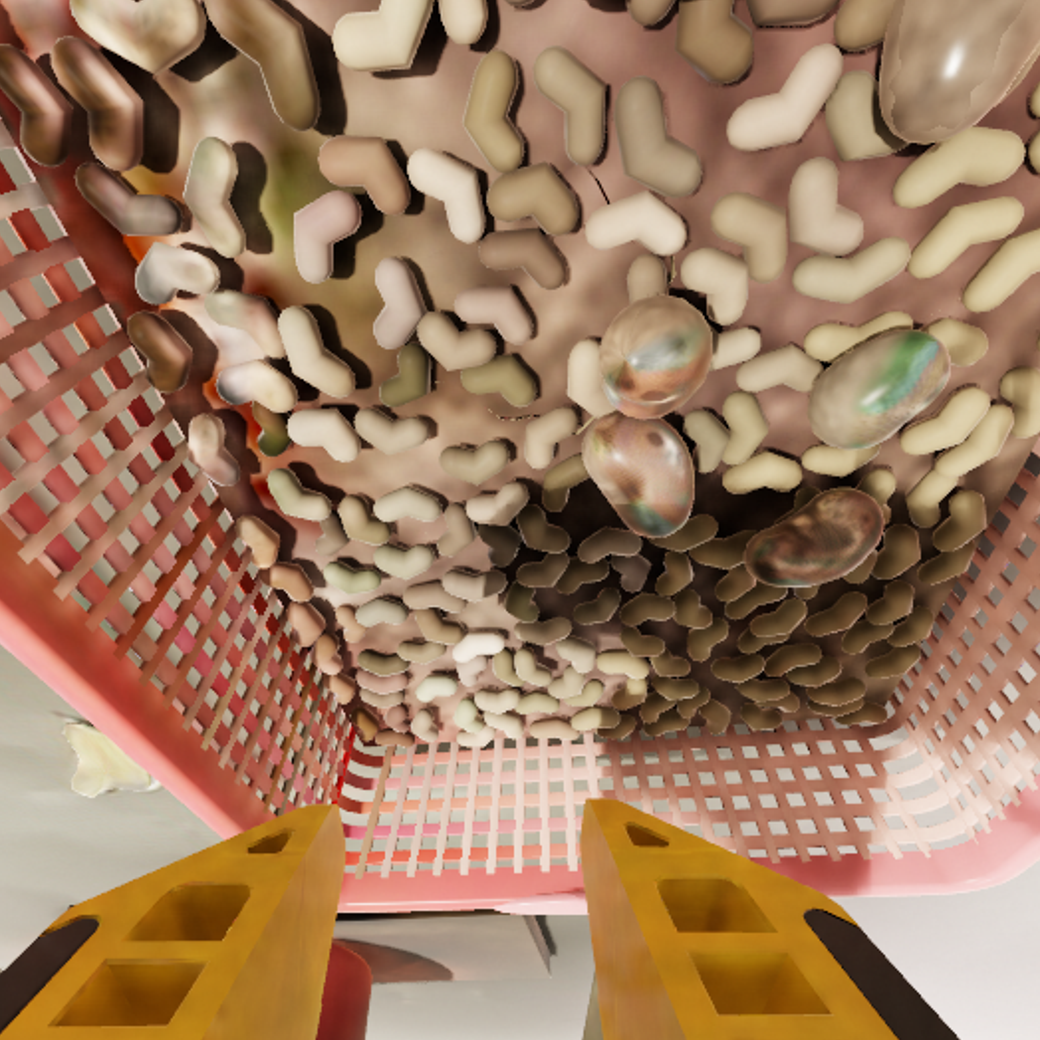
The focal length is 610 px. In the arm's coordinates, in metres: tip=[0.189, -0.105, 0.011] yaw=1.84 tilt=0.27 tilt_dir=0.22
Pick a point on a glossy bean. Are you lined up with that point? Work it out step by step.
Glossy bean: at (632, 457)
Spot straight below the gripper: (477, 510)
Gap right in the picture: about 0.035 m
Gap up in the picture: about 0.025 m
Picture right, in the arm's axes = (cos(yaw), sin(yaw)) = (cos(1.84), sin(1.84)) = (-0.266, 0.964)
Picture up, in the arm's axes = (-sin(yaw), cos(yaw)) = (-0.964, -0.266)
Move = gap right * picture right + gap up * picture up = 0.035 * (-0.266, 0.964) + 0.025 * (-0.964, -0.266) = (-0.033, 0.027) m
New position = tip + move = (0.189, -0.105) + (-0.033, 0.027) = (0.156, -0.078) m
Length of the move = sqrt((-0.033)^2 + 0.027^2) = 0.043 m
Lined up (within 0.02 m)? 0.043 >= 0.02, so no
